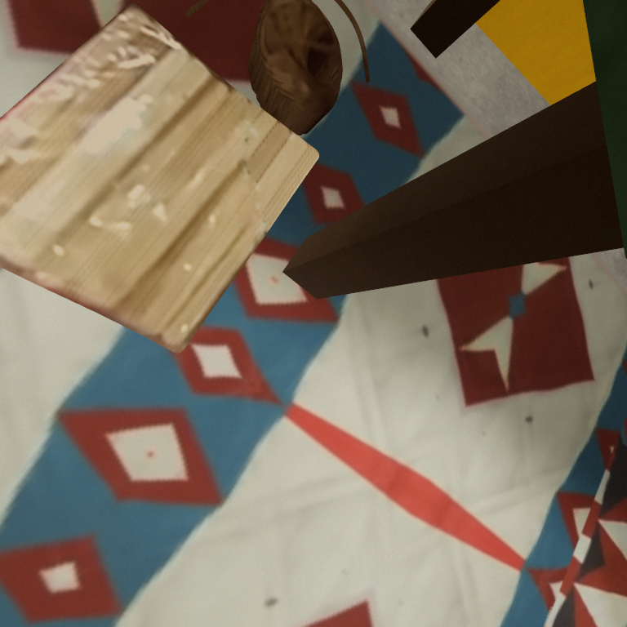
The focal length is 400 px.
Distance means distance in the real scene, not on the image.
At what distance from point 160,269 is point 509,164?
13.3 centimetres

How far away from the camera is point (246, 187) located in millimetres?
183

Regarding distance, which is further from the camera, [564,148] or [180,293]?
[180,293]

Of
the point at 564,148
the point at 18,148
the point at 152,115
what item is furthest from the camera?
the point at 152,115

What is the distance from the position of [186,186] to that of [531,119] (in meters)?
0.132

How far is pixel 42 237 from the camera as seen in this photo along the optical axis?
14.9cm

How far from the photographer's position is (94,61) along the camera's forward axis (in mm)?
158

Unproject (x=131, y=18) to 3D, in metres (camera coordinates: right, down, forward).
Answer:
(-0.075, -0.122, 0.164)

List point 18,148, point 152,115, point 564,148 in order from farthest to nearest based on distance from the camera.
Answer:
point 152,115 → point 18,148 → point 564,148

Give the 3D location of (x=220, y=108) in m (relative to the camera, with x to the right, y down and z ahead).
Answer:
(-0.042, -0.093, 0.179)

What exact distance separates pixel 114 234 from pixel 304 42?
0.561 ft

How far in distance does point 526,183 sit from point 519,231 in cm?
2.0

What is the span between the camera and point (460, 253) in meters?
0.148

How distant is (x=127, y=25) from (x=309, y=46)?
119 mm

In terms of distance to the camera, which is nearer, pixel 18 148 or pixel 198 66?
pixel 18 148

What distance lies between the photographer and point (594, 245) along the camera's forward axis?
4.37 inches

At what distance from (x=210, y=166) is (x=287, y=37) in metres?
0.118

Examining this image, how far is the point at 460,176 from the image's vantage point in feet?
0.452

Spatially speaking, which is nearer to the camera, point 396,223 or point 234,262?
point 396,223

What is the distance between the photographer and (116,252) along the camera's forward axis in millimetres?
159

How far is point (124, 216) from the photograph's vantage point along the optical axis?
0.529 ft

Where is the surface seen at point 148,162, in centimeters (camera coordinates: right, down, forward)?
(-6.9, -6.3, 16.6)

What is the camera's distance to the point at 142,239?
0.536ft
